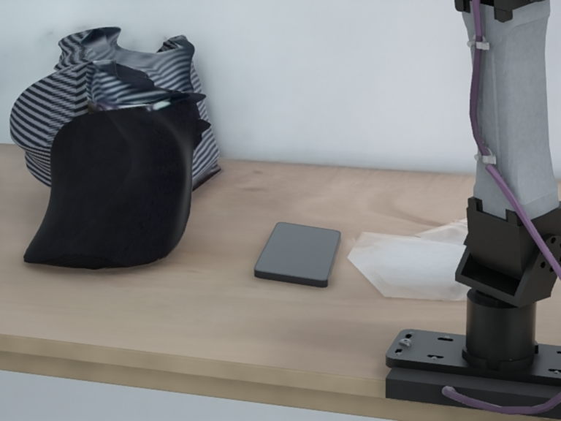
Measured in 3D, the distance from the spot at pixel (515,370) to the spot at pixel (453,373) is 0.2ft.
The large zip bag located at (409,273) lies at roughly 6.2ft from the camera.
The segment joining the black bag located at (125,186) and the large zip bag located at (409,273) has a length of 1.0ft.
